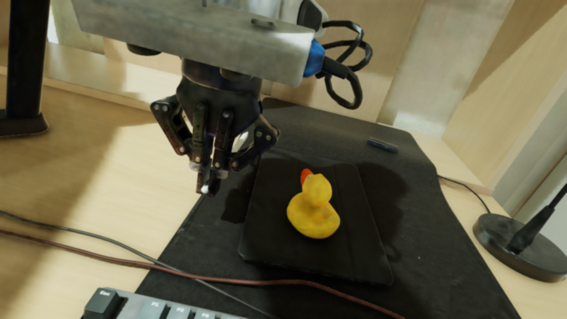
What distance is the black monitor @ (32,31) from the camera at in meters? Reply in plain English.
=> By my estimate, the black monitor @ (32,31) is 0.36 meters from the camera.
Of the point at (196,54) and the point at (362,307), which one is farther from the camera? Reply in plain English.
=> Out of the point at (362,307) and the point at (196,54), the one further from the camera is the point at (362,307).
Is the black gooseneck microphone @ (542,257) nearer to the camera than the mouse cable @ (82,251), or the other way round? Reply in plain English.
=> Checking the mouse cable @ (82,251) against the black gooseneck microphone @ (542,257), the one with less depth is the mouse cable.
